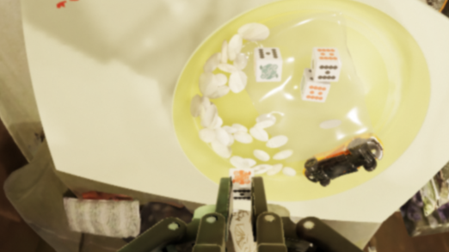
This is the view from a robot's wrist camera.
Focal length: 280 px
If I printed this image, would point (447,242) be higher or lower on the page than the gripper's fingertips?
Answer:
Point (447,242) is lower in the image.
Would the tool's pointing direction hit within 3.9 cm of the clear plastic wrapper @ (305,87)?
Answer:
No
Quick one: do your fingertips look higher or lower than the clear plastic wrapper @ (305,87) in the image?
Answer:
In the image, the fingertips appear lower than the clear plastic wrapper @ (305,87).
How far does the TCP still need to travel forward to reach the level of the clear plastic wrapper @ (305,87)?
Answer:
1.8 cm ahead.
